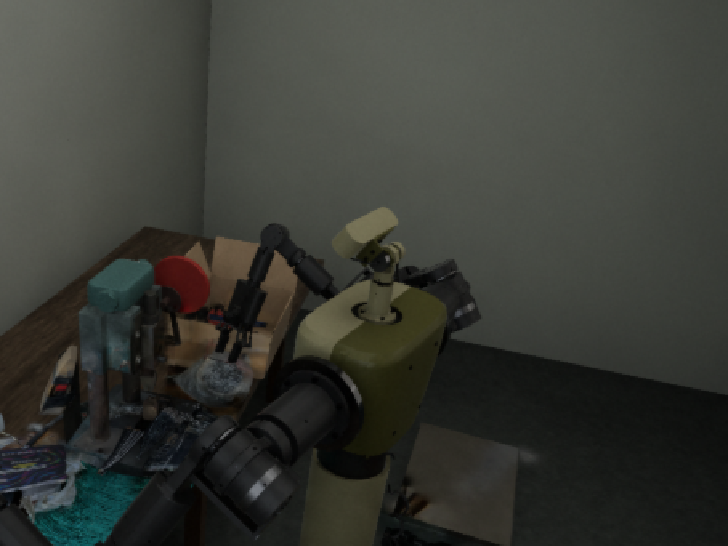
Q1. How far does the camera sit from the flat square board located at <480, 481> (feet)? Number only.
A1. 9.1

Q2. Depth to the white plastic bag located at <29, 500>, please. [feet] Number only.
A2. 4.4

Q3. At what distance from the camera does the spot at <47, 297> appear (feet)? Number only.
A3. 7.7

Q4. Does the spot at <119, 466> sit beyond the 10 feet mark from the camera? Return a boolean.
A4. false

Q5. Of the spot at <194, 508> and the spot at <408, 367>, which has the smaller depth?
A5. spot at <408, 367>

Q6. How much further from the lens than the spot at <372, 228> is the spot at <448, 498> (feet)? Number only.
A6. 4.8

Q7. Estimate depth: the spot at <353, 306>. [feet] Number only.
A7. 4.2

